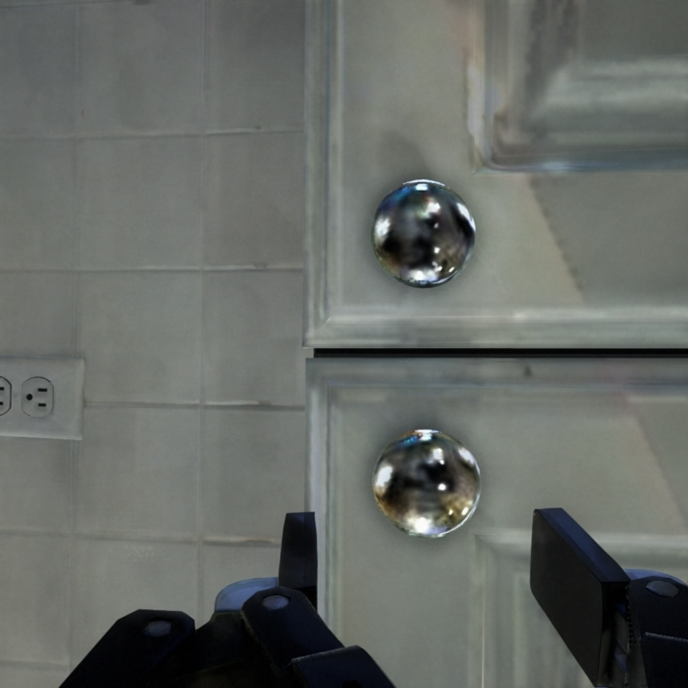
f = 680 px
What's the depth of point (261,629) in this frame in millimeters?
107 mm.

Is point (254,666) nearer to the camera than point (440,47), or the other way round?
Point (254,666).

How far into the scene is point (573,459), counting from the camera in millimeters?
223 mm.

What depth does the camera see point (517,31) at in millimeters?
234 mm.

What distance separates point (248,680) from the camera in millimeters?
109 mm.

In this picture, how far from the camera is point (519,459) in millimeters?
225 mm.

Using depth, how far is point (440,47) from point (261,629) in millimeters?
195 mm.

